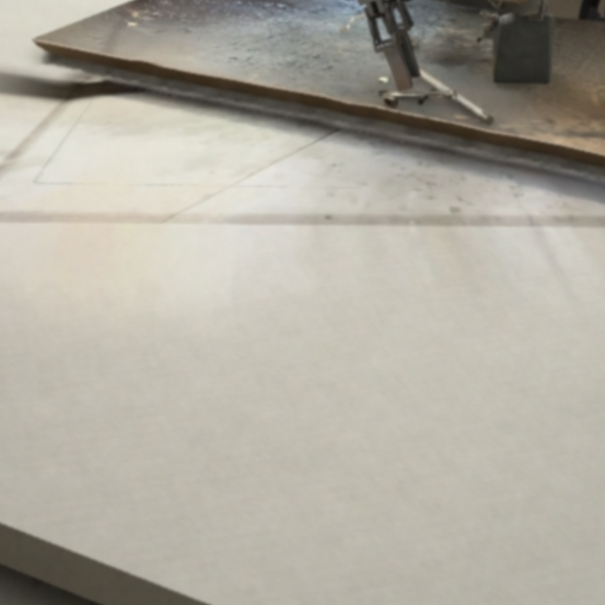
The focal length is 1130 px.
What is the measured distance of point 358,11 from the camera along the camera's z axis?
188.0 centimetres

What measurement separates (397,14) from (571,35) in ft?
0.962

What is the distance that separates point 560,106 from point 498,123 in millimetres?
120

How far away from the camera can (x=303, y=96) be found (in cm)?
152.1

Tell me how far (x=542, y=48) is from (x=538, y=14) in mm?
57

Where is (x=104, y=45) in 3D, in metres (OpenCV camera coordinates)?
(-0.297, -0.386, 1.695)

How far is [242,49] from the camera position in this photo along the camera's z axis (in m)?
1.705

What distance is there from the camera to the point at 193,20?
1808 mm

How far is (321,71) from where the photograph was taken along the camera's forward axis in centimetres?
164.5

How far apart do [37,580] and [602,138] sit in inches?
37.30

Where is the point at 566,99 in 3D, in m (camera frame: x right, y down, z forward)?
(0.378, -0.291, 1.593)

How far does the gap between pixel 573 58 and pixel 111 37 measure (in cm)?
71.7

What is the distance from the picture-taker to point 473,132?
144.7 cm

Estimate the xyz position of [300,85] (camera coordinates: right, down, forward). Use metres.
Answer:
(-0.003, -0.309, 1.596)

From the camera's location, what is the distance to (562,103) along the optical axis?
1579 millimetres

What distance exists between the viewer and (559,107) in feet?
5.137

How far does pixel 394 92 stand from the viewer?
1.573 m
